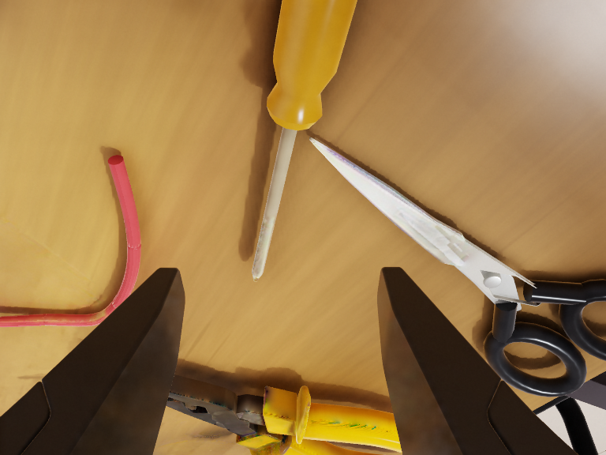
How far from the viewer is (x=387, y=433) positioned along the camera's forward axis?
0.256 meters

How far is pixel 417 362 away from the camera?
87 millimetres

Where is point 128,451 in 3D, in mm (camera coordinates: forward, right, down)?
(90, -28, 35)

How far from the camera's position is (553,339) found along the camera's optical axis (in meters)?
0.220

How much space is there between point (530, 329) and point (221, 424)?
0.138 meters

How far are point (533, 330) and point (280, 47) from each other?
0.152 m

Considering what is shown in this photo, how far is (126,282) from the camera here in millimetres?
200

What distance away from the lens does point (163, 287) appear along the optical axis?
0.345ft

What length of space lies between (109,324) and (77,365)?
0.011 m

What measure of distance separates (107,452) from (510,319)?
16.6 centimetres

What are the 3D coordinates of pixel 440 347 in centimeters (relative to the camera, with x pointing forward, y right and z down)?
(8.9, 2.1, 1.9)

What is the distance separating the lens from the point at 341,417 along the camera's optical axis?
0.835 feet

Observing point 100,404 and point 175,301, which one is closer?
point 100,404

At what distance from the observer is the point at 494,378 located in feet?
0.269

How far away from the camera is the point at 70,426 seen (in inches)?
2.89

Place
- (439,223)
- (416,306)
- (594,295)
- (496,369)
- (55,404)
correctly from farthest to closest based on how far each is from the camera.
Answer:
(496,369) → (594,295) → (439,223) → (416,306) → (55,404)

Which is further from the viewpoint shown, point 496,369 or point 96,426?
point 496,369
